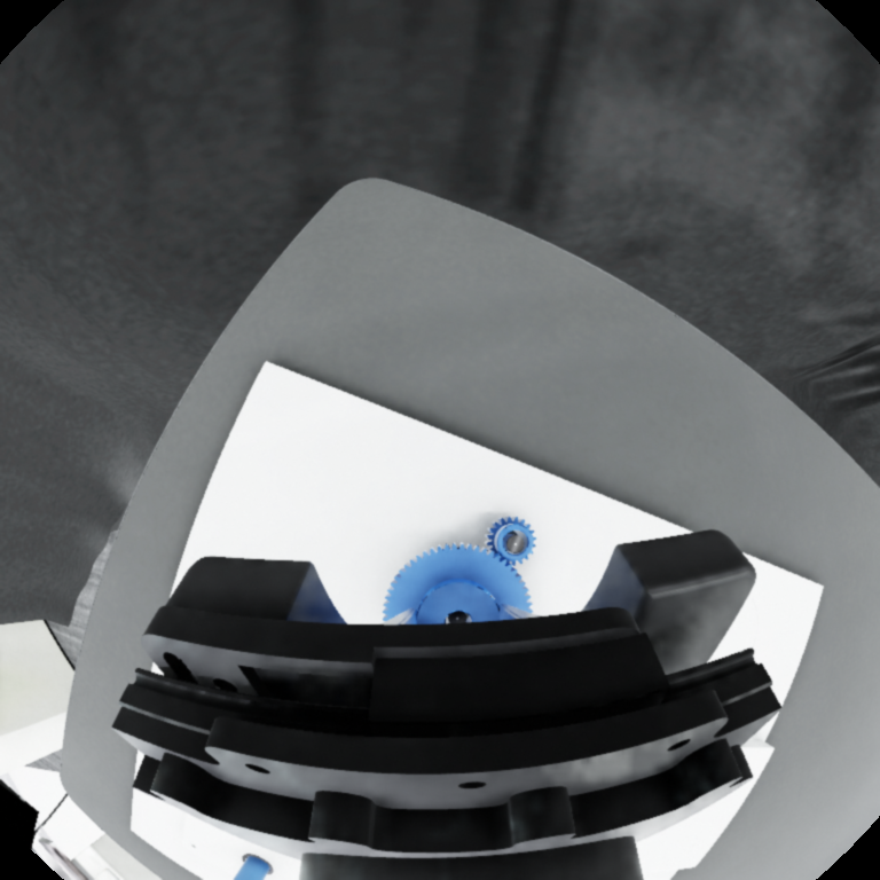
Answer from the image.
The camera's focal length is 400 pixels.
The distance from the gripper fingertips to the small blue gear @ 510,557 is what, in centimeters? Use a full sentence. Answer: The small blue gear @ 510,557 lies roughly 3.3 cm from the fingertips.
